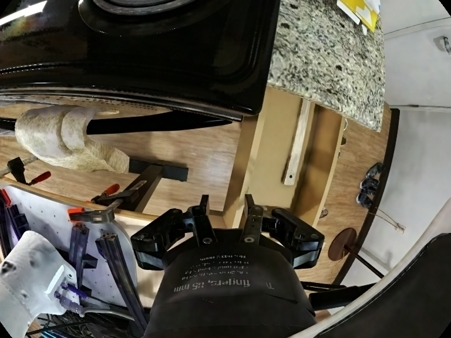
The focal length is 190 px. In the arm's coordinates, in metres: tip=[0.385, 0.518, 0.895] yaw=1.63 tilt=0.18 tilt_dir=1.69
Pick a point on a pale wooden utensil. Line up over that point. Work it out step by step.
Pale wooden utensil: pixel (291, 163)
Going straight down, the gripper lands at: (197, 142)
Gap right in the picture ≈ 0.162 m
Gap up in the picture ≈ 0.013 m, ignoring height (the point only appears below the landing spot because of the viewpoint)
Picture right, in the arm's axes = (cos(yaw), sin(yaw)) = (cos(1.63), sin(1.63)) = (-0.059, 0.998)
Picture up, in the arm's axes = (-sin(yaw), cos(yaw)) = (-0.998, -0.059)
Move = gap right × picture right + gap up × picture up = 0.162 × (-0.059, 0.998) + 0.013 × (-0.998, -0.059) = (-0.023, 0.161) m
New position = tip + move = (0.385, 0.518) + (-0.023, 0.161) = (0.362, 0.679) m
Length of the move = √((-0.023)² + 0.161²) = 0.163 m
Already lined up (within 0.02 m)? 0.163 ≥ 0.02, so no
